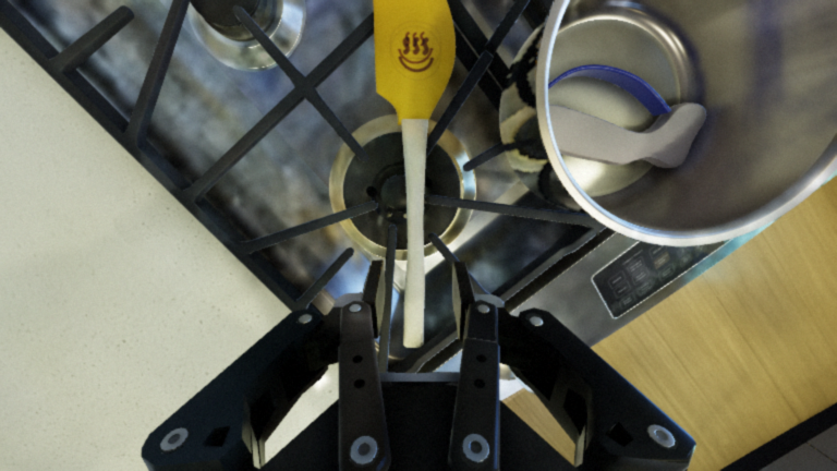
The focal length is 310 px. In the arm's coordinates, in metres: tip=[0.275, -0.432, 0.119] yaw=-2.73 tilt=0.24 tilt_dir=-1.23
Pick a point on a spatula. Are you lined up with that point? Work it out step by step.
Spatula: at (401, 63)
Spot straight below the gripper: (416, 238)
Offset right in the image ≈ -0.011 m
Offset up in the image ≈ 0.136 m
Image right, in the arm's axes = (cos(yaw), sin(yaw)) = (cos(-2.73), sin(-2.73)) = (-0.916, -0.400)
Image up, in the arm's axes = (-sin(yaw), cos(yaw)) = (0.400, -0.916)
Move = offset right * image right + offset up * image up = -0.011 * (-0.916, -0.400) + 0.136 * (0.400, -0.916) = (0.064, -0.120) m
Goal = tip + move = (0.275, -0.432) + (0.064, -0.120) = (0.339, -0.552) m
Distance to move = sqrt(0.064^2 + (-0.120)^2) = 0.136 m
Lined up (within 0.02 m)? 0.136 >= 0.02, so no
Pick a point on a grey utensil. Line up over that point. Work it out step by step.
Grey utensil: at (675, 140)
Spot straight below the gripper: (416, 238)
Offset right in the image ≈ 0.195 m
Offset up in the image ≈ 0.079 m
Image right, in the arm's axes = (cos(yaw), sin(yaw)) = (cos(-2.73), sin(-2.73)) = (-0.916, -0.400)
Image up, in the arm's axes = (-sin(yaw), cos(yaw)) = (0.400, -0.916)
Move = offset right * image right + offset up * image up = 0.195 * (-0.916, -0.400) + 0.079 * (0.400, -0.916) = (-0.147, -0.150) m
Goal = tip + move = (0.275, -0.432) + (-0.147, -0.150) = (0.128, -0.582) m
Distance to move = sqrt((-0.147)^2 + (-0.150)^2) = 0.210 m
Lined up before moving (within 0.02 m)? 0.210 >= 0.02, so no
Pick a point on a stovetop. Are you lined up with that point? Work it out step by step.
Stovetop: at (55, 68)
Spot straight below the gripper: (416, 238)
Offset right in the image ≈ -0.277 m
Offset up in the image ≈ 0.134 m
Image right, in the arm's axes = (cos(yaw), sin(yaw)) = (cos(-2.73), sin(-2.73)) = (-0.916, -0.400)
Image up, in the arm's axes = (-sin(yaw), cos(yaw)) = (0.400, -0.916)
Move = offset right * image right + offset up * image up = -0.277 * (-0.916, -0.400) + 0.134 * (0.400, -0.916) = (0.307, -0.012) m
Goal = tip + move = (0.275, -0.432) + (0.307, -0.012) = (0.582, -0.444) m
Distance to move = sqrt(0.307^2 + (-0.012)^2) = 0.307 m
Lined up (within 0.02 m)? 0.307 >= 0.02, so no
